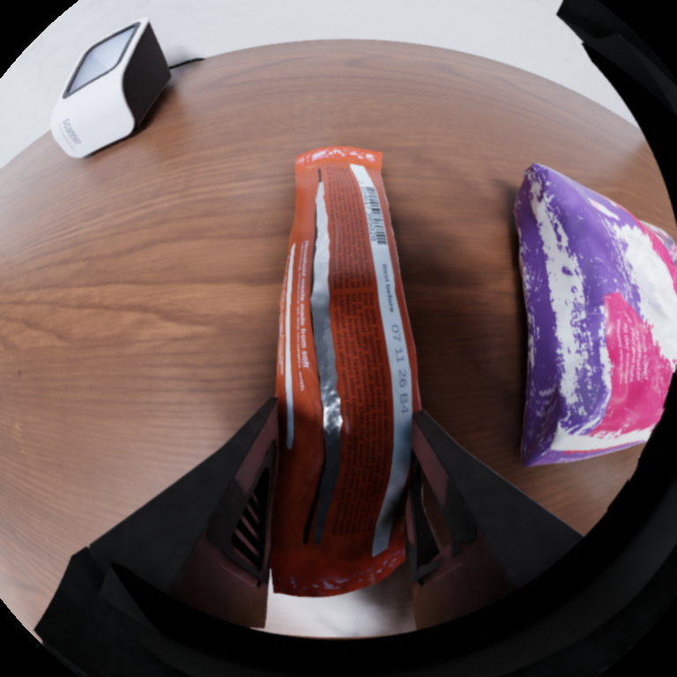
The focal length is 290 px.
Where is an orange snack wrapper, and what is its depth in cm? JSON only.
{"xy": [365, 377], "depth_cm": 8.3}
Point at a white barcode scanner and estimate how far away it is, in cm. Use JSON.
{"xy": [121, 95], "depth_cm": 12.7}
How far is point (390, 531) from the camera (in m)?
0.083
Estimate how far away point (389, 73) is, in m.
0.189
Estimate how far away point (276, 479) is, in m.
0.088
